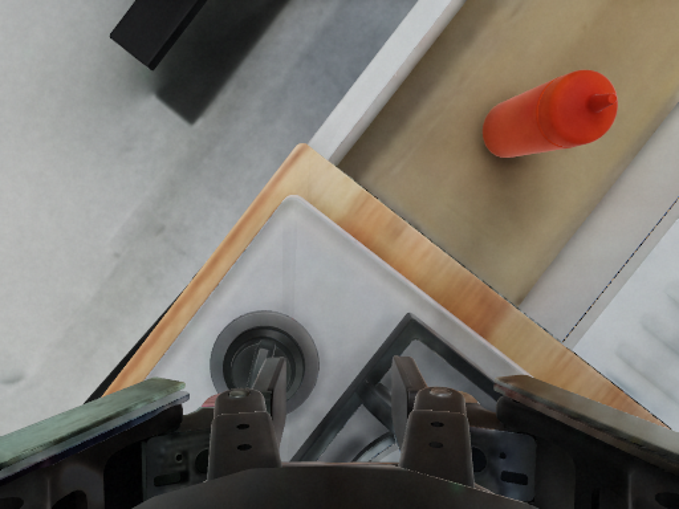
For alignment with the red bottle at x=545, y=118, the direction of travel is right.
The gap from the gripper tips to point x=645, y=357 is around 0.164m.
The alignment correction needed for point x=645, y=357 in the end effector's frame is 0.146m right and 0.011m down.
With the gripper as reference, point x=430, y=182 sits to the right.
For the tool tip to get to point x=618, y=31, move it 0.174m right, 0.171m up and 0.164m forward.
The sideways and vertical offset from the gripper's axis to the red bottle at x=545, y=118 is 0.094m right and 0.100m up.
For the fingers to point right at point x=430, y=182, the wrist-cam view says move up.
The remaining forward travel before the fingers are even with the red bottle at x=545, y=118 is 0.072m.
